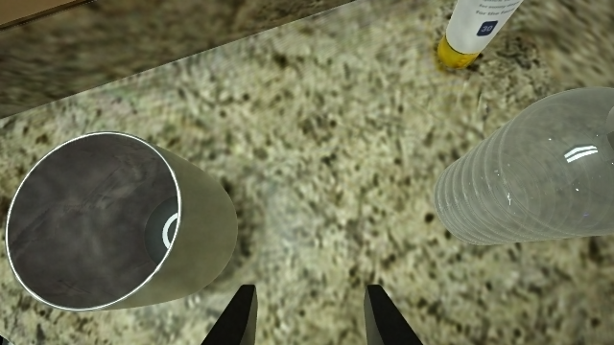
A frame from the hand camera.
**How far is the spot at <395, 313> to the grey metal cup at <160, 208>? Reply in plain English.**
The straight-line distance between the spot at <395, 313> and the grey metal cup at <160, 208> is 20.5 cm.

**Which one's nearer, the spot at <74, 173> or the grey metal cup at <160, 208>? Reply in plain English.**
Between the spot at <74, 173> and the grey metal cup at <160, 208>, the lens is nearest to the spot at <74, 173>.

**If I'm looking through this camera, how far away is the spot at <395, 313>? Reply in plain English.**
The depth of the spot at <395, 313> is 8.8 cm.

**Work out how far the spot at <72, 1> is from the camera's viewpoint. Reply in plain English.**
The distance between the camera and the spot at <72, 1> comes out to 21.5 cm.

